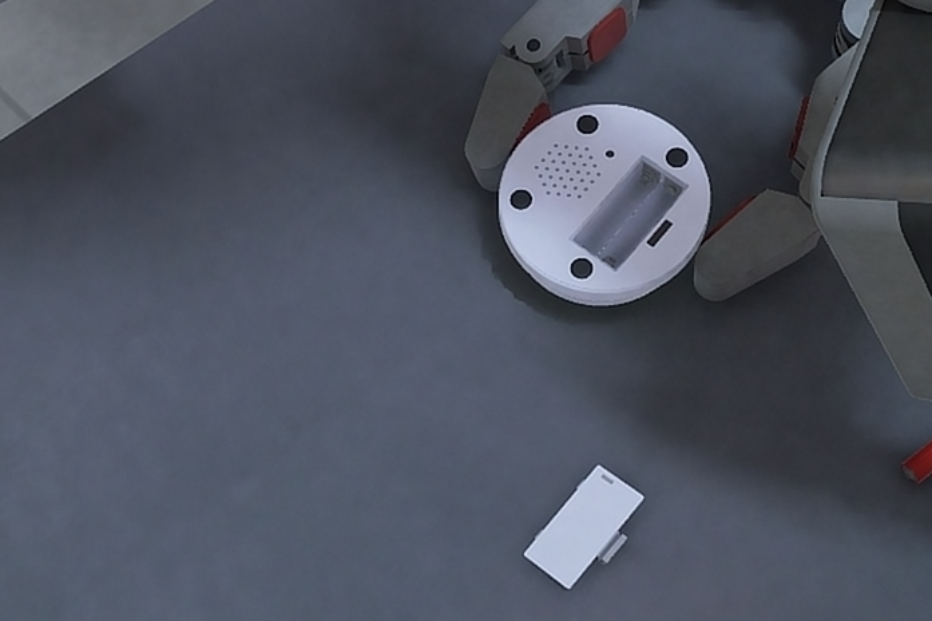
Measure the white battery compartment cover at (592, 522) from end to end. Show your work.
Real size ≈ 5.0 cm
Endpoints: (549, 575), (625, 484)
Size in pixels = √((625 − 549)² + (575 − 484)²) = 119 px
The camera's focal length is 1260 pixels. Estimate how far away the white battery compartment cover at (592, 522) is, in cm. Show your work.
Depth = focal length × real size / size in pixels = 1260 × 5.0 / 119 = 52.9 cm
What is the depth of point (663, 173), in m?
0.533
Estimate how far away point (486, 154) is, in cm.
54.9
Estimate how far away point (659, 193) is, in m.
0.541
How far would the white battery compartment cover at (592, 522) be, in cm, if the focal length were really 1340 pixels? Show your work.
Depth = focal length × real size / size in pixels = 1340 × 5.0 / 119 = 56.3 cm
